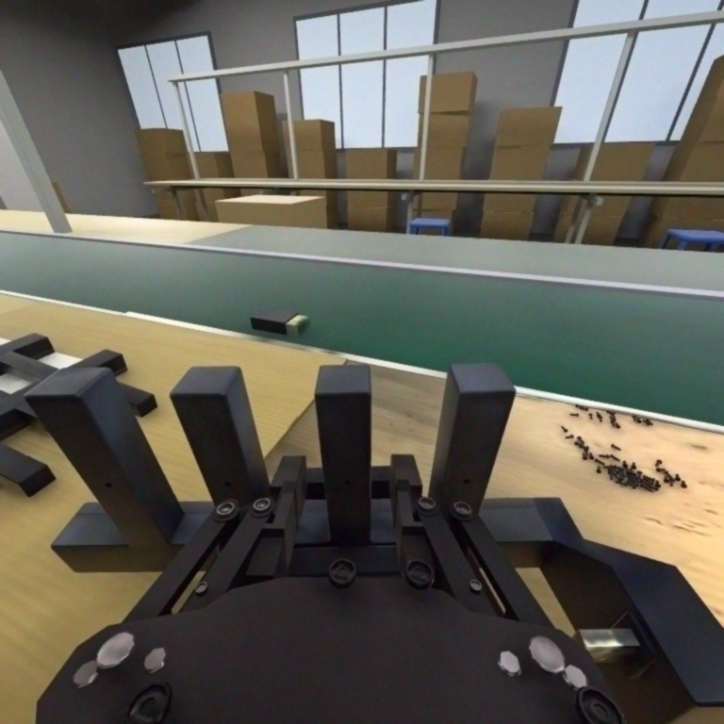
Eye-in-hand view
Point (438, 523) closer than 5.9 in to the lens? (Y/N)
Y.
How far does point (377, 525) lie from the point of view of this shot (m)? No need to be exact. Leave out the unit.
0.14
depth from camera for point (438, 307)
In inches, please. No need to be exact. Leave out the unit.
19
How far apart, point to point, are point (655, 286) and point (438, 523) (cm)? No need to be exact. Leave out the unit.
67
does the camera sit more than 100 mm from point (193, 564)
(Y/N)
N.
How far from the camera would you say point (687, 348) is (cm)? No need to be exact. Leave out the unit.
38
